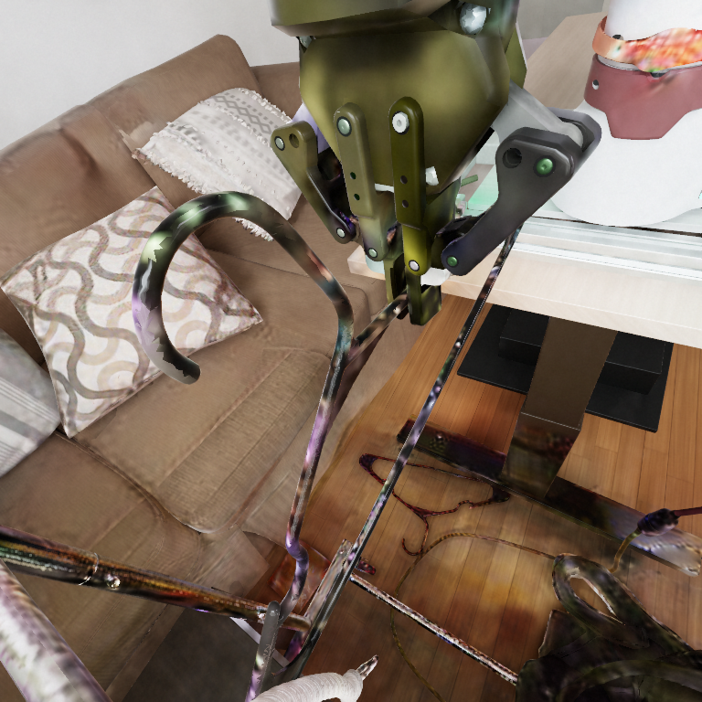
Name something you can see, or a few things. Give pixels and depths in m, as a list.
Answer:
- black hanger [150, 300]: 0.088 m
- clothes rack [33, 646]: 0.180 m

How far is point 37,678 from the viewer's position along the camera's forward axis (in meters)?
0.170

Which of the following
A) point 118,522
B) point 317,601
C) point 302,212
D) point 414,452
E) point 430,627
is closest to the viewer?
point 118,522

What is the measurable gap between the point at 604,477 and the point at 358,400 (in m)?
0.673

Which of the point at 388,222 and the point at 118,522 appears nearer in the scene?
the point at 388,222

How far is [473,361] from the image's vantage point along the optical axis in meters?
1.115

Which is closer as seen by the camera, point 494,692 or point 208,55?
point 494,692

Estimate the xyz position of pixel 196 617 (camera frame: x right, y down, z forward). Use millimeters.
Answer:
(-224, 388, 550)

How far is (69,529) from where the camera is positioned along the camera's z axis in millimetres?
656

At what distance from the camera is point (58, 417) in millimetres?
844

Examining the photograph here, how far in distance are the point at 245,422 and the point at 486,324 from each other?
31.76 inches

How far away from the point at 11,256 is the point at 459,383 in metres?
1.269

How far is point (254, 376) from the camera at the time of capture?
32.75 inches

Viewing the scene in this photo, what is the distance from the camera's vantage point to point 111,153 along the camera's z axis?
1073 millimetres

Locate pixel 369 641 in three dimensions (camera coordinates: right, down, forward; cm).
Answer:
(4.2, 65.6, 85.4)

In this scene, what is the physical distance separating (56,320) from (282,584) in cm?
79.8

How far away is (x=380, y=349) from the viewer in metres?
1.148

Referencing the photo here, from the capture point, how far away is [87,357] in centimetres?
76.6
